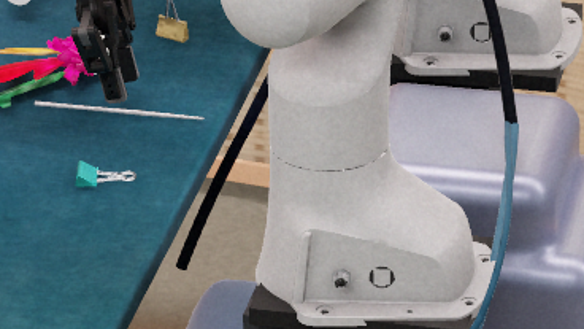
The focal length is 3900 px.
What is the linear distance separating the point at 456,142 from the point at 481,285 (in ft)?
0.838

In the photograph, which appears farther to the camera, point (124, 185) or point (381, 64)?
point (124, 185)

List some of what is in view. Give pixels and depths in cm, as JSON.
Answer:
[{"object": "teal binder clip", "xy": [84, 170], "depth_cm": 383.1}, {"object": "colourful feather shuttlecock", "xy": [43, 67], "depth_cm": 399.8}, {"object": "pale yellow binder clip", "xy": [173, 29], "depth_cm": 408.9}]

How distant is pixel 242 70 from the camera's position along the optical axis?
158.67 inches

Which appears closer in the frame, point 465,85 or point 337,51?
point 337,51

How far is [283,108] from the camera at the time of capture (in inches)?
138.75

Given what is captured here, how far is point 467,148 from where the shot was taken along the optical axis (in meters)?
3.815

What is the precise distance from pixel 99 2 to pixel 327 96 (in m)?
0.442

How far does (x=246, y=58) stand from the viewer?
4055 mm

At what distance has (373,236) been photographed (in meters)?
3.552

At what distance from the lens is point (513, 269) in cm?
377.9

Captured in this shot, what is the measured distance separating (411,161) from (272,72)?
0.303 metres

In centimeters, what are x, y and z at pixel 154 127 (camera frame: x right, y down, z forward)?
(-13.8, -3.7, 392.5)

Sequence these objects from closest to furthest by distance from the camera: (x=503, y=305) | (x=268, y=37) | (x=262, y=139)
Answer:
(x=268, y=37) → (x=503, y=305) → (x=262, y=139)

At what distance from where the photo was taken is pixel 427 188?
3.609 m

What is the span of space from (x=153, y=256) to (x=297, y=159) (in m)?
0.238

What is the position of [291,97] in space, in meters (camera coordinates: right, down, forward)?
(-0.001, -0.060, 3.512)

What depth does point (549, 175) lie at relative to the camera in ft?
12.413
